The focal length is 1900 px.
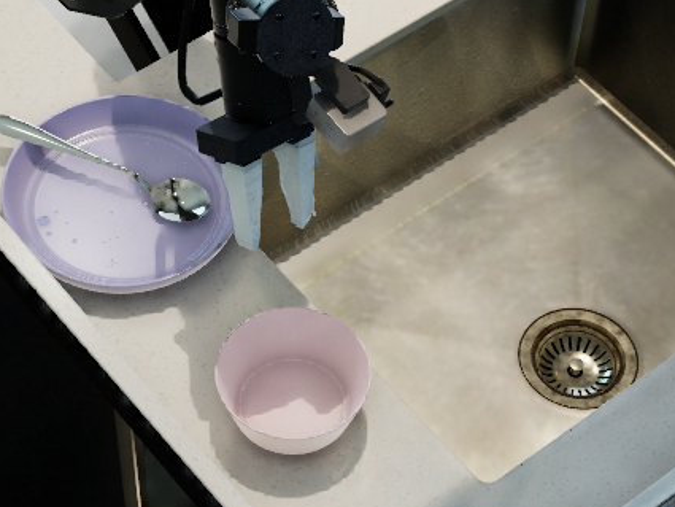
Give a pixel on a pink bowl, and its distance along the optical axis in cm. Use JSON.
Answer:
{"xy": [269, 383], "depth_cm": 147.3}

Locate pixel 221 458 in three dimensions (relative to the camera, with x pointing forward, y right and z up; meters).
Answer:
(1.436, -0.088, -0.155)

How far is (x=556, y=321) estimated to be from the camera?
177.6 cm

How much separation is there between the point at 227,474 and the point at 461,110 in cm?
57.2

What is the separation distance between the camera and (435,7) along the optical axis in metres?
1.72

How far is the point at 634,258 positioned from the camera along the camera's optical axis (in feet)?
5.98

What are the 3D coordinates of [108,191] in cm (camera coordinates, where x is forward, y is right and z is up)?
(157.7, -19.0, 5.1)

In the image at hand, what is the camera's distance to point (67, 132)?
63.19 inches

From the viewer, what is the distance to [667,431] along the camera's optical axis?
1464 millimetres

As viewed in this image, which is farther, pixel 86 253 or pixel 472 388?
pixel 472 388

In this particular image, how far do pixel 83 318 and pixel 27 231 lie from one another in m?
0.13

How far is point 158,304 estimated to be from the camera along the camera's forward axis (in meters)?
1.52

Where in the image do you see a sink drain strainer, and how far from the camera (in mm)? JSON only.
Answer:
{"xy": [591, 355], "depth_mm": 1779}

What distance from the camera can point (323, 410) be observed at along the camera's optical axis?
1.46 meters

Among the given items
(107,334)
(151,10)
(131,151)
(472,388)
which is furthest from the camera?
(151,10)

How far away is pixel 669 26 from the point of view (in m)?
1.80

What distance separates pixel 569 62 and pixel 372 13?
0.31m

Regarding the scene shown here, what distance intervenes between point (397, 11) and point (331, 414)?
0.43 metres

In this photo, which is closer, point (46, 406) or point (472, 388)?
point (472, 388)
